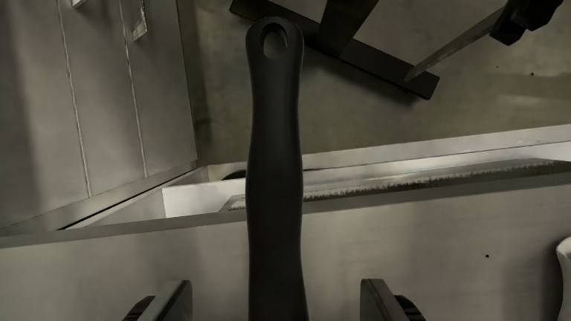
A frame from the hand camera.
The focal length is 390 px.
Is it more than 6 cm from the camera to the frying pan at <279, 143>? Answer yes or no.
=> yes
Please tell me the depth of point <539, 227> as seen from the camera. Report lengths in cm.
=> Estimated at 25.1 cm.
Tell me how far into the scene point <566, 71> sits, measured from the camera. Report lengths in cm.
=> Looks like 114.9 cm.
does the camera sit more than 50 cm from point <381, 66>
Answer yes or no.
=> yes
Distance of point <190, 73> from the lens, in cm?
=> 115.7 cm from the camera.
Depth of point <230, 205> from the viewer, in cm?
=> Estimated at 57.4 cm.
From the camera, how far is point <78, 252>, in cm?
=> Somewhere near 25.5 cm.
